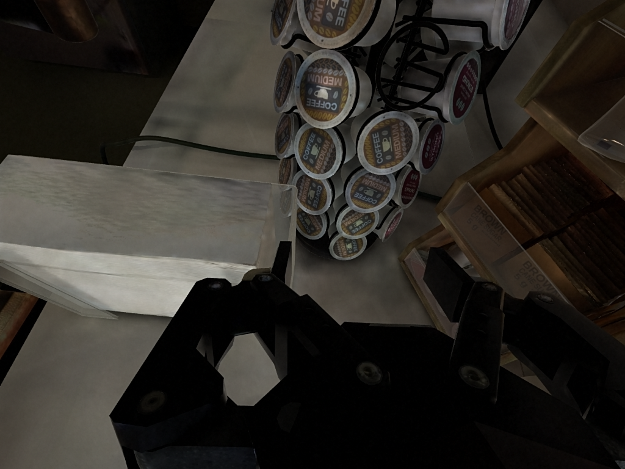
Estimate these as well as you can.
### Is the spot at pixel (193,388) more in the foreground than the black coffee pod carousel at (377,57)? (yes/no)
Yes

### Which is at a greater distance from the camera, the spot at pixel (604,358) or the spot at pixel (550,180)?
The spot at pixel (550,180)

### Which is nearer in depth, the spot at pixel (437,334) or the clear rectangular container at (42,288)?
The spot at pixel (437,334)

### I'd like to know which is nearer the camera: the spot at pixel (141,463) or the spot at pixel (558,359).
The spot at pixel (141,463)

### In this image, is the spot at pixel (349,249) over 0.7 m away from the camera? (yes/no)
No

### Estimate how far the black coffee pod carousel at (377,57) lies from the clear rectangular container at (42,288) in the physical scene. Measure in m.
0.363 m

